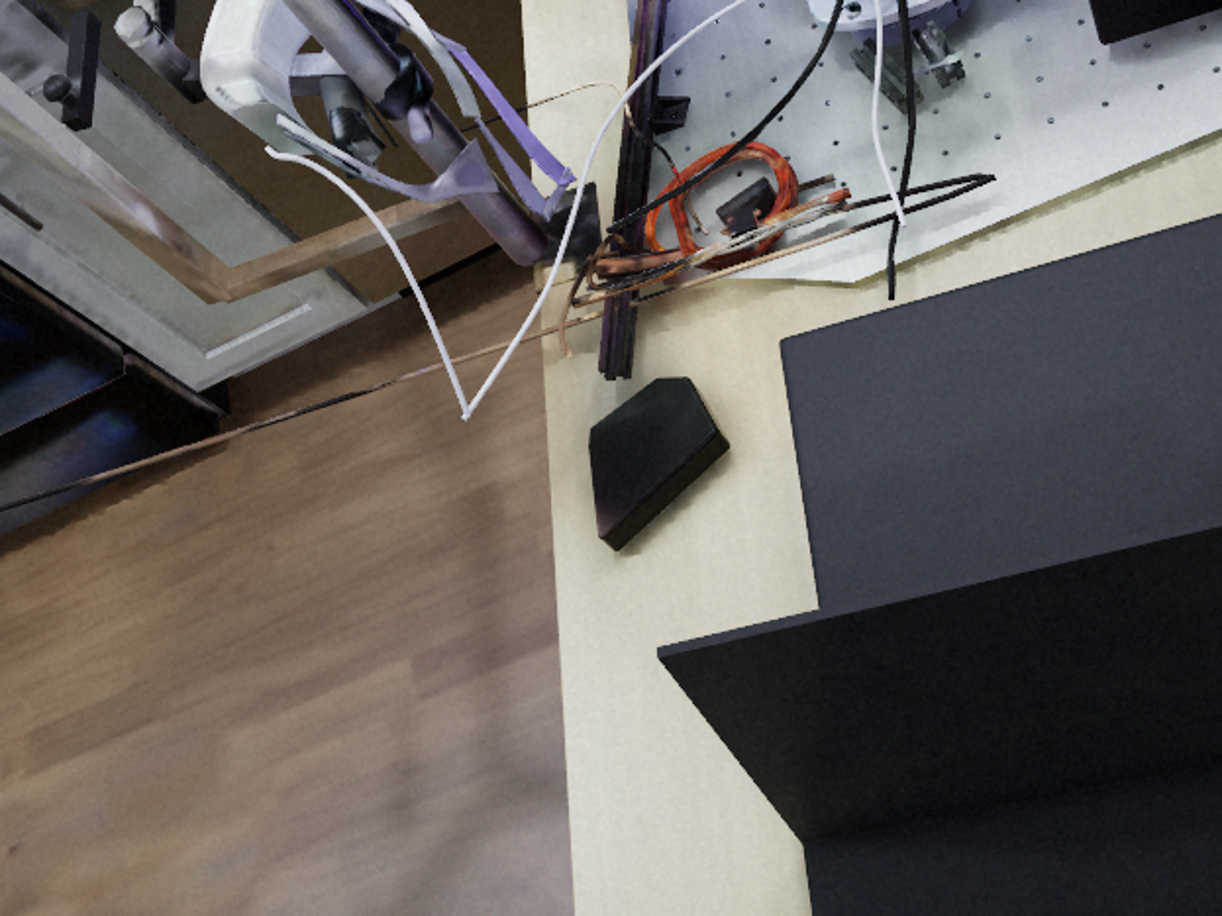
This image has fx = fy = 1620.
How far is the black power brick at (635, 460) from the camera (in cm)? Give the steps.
True size ≈ 10.9 cm
Endpoints: (594, 499), (703, 398)
Size in the image = √((703 - 594)² + (499 - 398)²) = 149 px
Depth = focal length × true size / size in the image = 1620 × 10.9 / 149 = 118.5 cm
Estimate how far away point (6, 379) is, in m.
2.074
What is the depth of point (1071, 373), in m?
1.019
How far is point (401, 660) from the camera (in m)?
2.107
